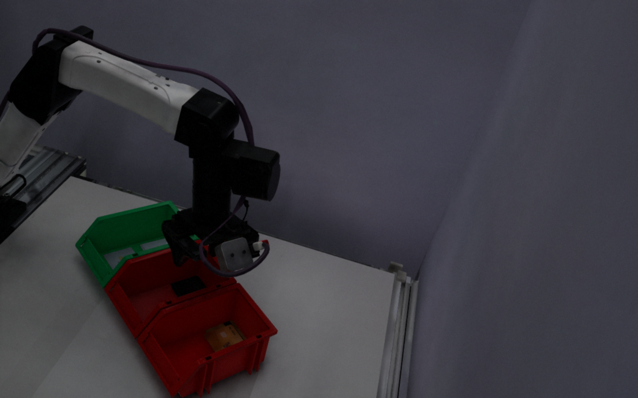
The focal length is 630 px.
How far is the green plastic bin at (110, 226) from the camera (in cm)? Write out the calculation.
True span ≈ 18.6 cm
Opposite edges: (85, 262), (175, 206)
Span in pixels = sqrt((175 - 85)^2 + (262 - 206)^2) = 106 px
Distance = focal length * true span / span in pixels = 630 * 18.6 / 106 = 110.5 cm
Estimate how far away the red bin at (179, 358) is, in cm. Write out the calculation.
True span ≈ 18.6 cm
Opposite edges: (152, 366), (265, 315)
Span in pixels = sqrt((265 - 152)^2 + (366 - 315)^2) = 124 px
Distance = focal length * true span / span in pixels = 630 * 18.6 / 124 = 94.5 cm
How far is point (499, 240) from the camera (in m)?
0.75
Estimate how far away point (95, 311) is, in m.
1.04
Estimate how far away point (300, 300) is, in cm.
116.6
